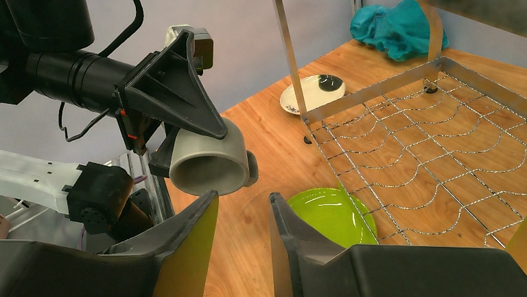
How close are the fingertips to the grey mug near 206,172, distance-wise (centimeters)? 13.8 centimeters.
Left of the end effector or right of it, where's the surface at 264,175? Right, I think.
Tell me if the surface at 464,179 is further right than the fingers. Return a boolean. true
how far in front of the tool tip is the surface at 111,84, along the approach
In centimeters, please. Around 13.6 centimeters to go.
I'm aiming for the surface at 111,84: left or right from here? Left, no doubt.
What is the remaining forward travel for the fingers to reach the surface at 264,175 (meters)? Roughly 0.248 meters.
